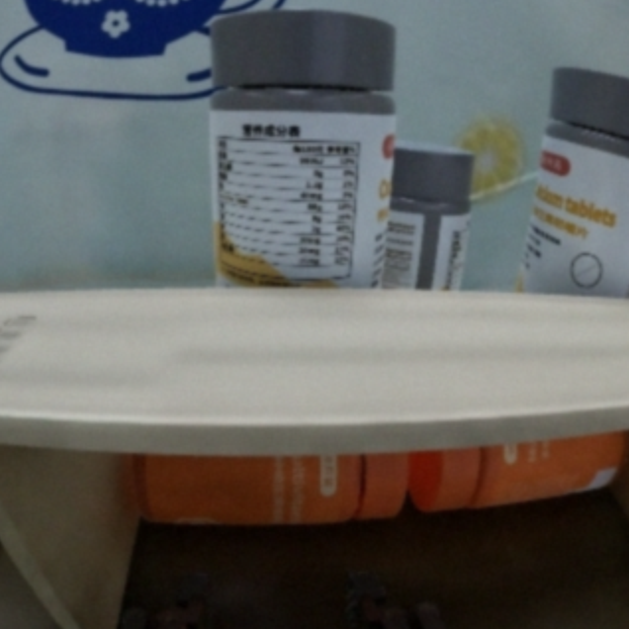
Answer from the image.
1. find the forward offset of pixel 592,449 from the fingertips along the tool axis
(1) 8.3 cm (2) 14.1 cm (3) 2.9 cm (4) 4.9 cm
3
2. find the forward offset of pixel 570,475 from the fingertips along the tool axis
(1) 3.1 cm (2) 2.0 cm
1
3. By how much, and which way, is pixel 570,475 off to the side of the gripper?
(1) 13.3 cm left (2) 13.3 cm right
2
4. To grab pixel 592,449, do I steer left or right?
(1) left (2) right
2
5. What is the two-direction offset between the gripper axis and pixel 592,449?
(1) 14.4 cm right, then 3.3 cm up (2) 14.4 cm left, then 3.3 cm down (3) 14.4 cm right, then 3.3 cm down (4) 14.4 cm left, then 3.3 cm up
1
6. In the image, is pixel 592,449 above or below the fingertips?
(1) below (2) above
2
